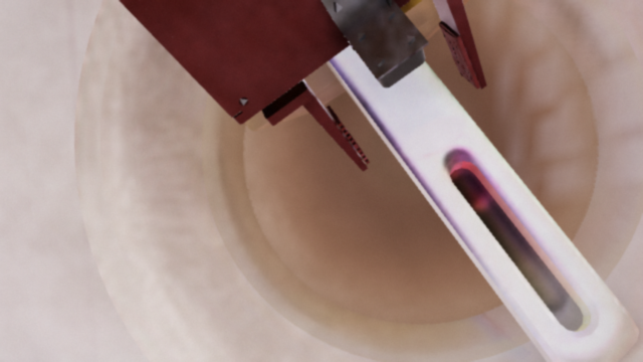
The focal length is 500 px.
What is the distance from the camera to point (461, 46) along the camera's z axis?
0.281m

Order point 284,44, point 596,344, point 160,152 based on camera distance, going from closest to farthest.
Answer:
point 284,44 → point 596,344 → point 160,152

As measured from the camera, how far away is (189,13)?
0.209 metres

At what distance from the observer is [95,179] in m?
0.284

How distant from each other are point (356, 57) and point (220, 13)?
136 millimetres

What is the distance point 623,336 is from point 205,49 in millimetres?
249

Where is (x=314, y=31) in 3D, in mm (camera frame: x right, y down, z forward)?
(-3, -69, 233)

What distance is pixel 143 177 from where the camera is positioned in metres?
0.298

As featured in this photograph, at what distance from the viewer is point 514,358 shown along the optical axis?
11.86 inches

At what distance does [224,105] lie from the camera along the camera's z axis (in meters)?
0.242

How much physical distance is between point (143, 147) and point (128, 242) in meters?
0.059

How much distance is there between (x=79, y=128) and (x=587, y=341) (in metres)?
0.300

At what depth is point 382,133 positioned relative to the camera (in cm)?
31.7

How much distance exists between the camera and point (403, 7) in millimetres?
246

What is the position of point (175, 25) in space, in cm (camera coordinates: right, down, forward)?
(-6.1, -6.5, 21.0)

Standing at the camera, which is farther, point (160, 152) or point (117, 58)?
point (160, 152)

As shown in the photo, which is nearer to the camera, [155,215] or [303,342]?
[155,215]
